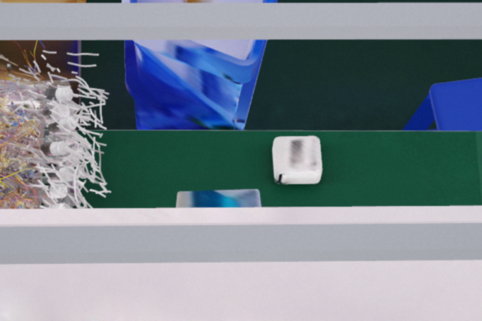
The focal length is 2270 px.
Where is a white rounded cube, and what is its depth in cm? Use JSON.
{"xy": [296, 154], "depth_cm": 443.9}
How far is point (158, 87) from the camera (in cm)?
497.3
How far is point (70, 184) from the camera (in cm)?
433.3
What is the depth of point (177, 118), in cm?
505.0
